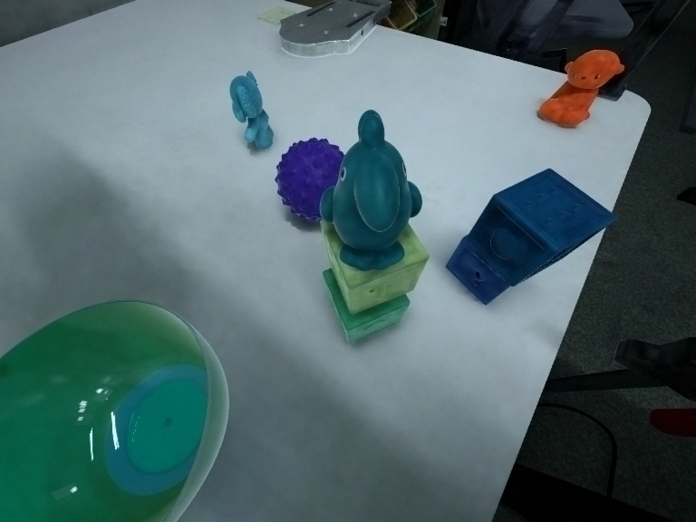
* **depth at the light green block at pixel (385, 288):** 0.173 meters
* **the dark blue block at pixel (512, 245) distance from lens:** 0.180 meters
* **the teal toy at pixel (376, 177) depth from viewpoint:** 0.098 meters
* **the grey plate at pixel (319, 34) depth value:** 0.516 meters
